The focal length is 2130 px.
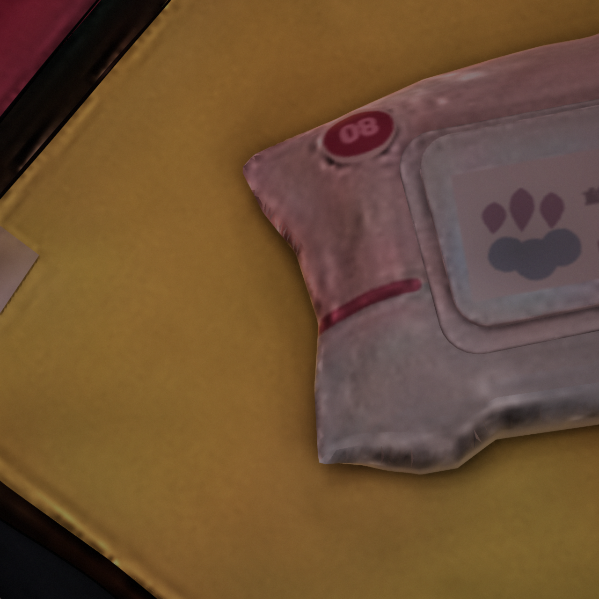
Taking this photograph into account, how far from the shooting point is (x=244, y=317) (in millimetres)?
567

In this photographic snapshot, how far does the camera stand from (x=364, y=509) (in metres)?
0.55

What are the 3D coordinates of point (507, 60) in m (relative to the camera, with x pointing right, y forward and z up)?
(0.055, 0.564, 0.064)

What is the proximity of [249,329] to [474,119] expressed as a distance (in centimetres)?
8.2

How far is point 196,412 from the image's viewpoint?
1.837 ft

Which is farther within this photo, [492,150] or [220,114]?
[220,114]

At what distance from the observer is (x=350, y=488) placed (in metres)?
0.55

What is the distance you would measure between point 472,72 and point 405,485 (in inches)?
4.34

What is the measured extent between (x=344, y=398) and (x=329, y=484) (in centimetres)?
2.7

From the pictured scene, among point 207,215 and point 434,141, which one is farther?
point 207,215

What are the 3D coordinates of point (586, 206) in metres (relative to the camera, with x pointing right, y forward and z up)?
(0.071, 0.529, 0.023)

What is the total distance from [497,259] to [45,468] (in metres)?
0.13

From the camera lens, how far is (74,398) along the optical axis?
564mm

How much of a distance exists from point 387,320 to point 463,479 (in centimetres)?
4.9

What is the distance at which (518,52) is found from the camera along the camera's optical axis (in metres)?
0.57

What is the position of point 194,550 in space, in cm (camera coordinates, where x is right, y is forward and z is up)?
(-2.7, 54.8, -6.5)

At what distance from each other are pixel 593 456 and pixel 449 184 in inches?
3.16

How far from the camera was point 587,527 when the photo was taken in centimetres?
54.2

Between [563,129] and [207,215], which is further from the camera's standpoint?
[207,215]

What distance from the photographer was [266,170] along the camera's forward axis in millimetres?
564

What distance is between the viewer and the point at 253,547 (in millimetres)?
547
